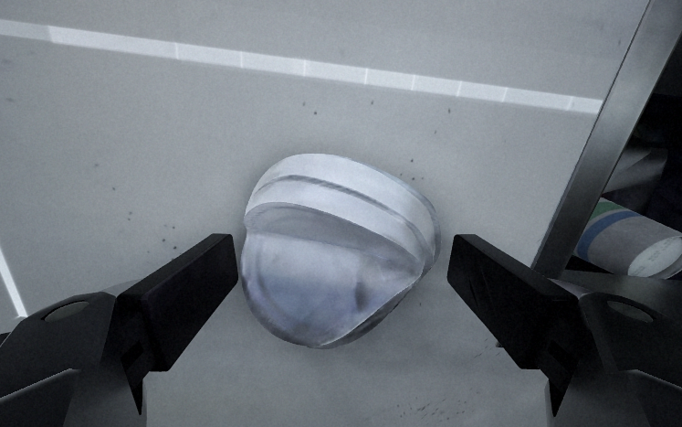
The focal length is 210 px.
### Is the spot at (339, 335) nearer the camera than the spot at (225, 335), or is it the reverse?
The spot at (339, 335) is in front.

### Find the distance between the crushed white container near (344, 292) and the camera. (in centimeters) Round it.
Somewhere near 9cm.

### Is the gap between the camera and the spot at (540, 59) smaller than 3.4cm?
No

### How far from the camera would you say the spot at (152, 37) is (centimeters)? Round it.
Maybe 8cm.

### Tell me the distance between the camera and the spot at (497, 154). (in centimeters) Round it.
9cm.

